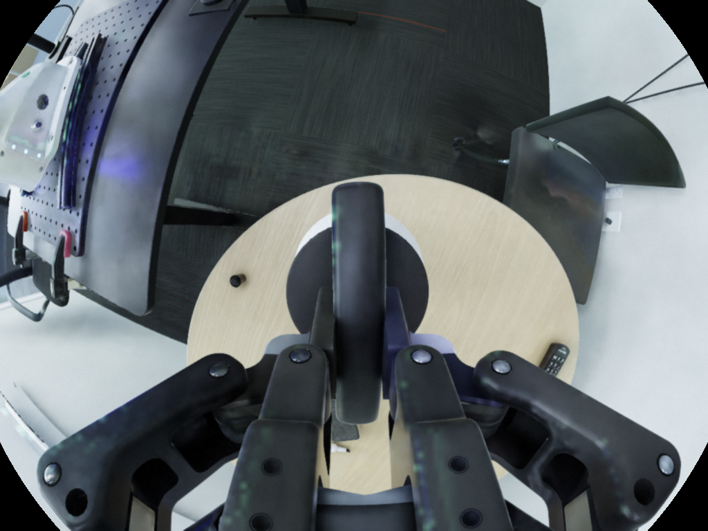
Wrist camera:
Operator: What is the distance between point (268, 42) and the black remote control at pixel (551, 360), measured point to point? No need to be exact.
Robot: 61 in
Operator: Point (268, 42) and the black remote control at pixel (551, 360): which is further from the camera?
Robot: point (268, 42)
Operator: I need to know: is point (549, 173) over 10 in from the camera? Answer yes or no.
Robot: yes
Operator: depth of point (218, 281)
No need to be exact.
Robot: 15 in
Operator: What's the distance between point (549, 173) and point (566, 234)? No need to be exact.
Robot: 7 in
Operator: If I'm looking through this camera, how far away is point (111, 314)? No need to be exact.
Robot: 43 in
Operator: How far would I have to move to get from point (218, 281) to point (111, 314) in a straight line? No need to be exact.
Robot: 54 in
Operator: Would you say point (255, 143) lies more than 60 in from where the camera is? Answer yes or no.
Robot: no
